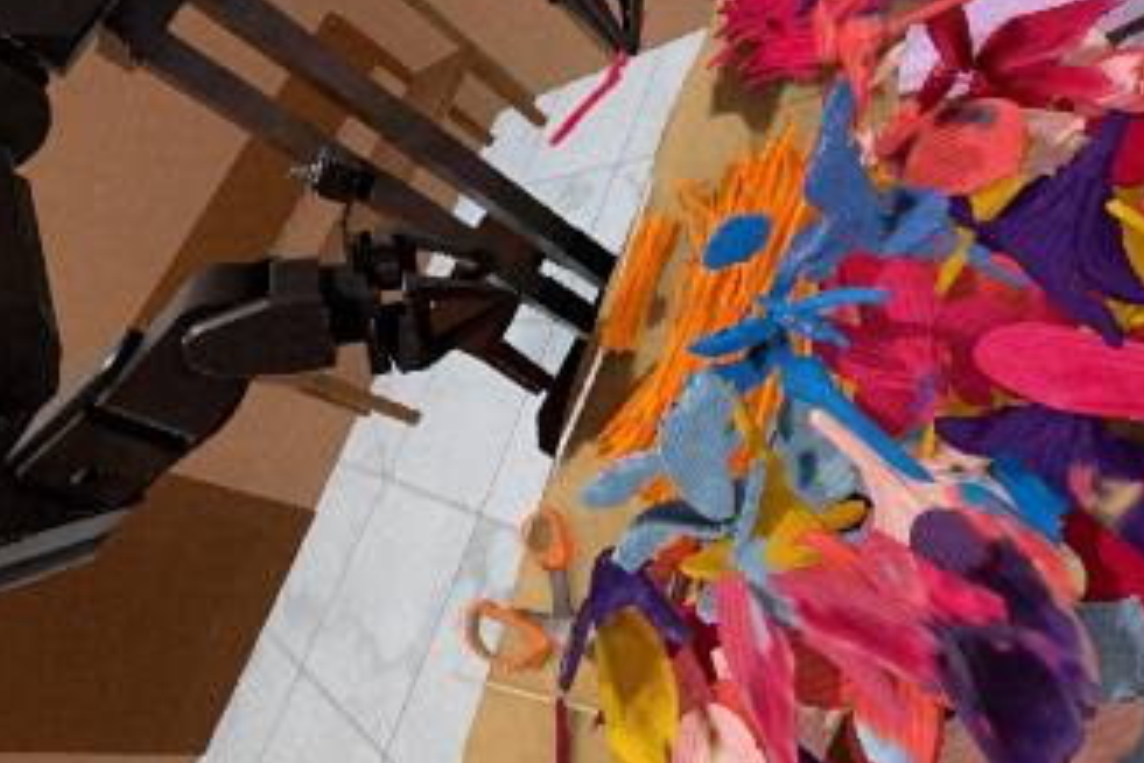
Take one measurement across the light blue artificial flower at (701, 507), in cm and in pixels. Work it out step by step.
Actual size ≈ 9.5 cm
Opposite edges: (612, 562), (765, 469)
Apparent size = √((765 − 612)² + (562 − 469)²) = 179 px
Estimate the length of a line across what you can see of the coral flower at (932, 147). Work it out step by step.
Actual size ≈ 7.1 cm
Opposite edges: (875, 147), (1024, 147)
Apparent size = 1024 − 875 = 149 px
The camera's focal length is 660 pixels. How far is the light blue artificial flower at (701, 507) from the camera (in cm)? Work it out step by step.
Depth = focal length × actual size / apparent size = 660 × 9.5 / 179 = 35.0 cm
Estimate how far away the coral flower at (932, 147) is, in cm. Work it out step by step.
Depth = focal length × actual size / apparent size = 660 × 7.1 / 149 = 31.4 cm
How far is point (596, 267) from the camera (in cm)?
113.2
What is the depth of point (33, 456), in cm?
44.4
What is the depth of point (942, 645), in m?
0.27
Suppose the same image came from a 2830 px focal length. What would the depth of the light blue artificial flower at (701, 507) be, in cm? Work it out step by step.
Depth = focal length × actual size / apparent size = 2830 × 9.5 / 179 = 150.2 cm
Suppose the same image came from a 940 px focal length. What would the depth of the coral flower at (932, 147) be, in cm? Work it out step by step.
Depth = focal length × actual size / apparent size = 940 × 7.1 / 149 = 44.8 cm
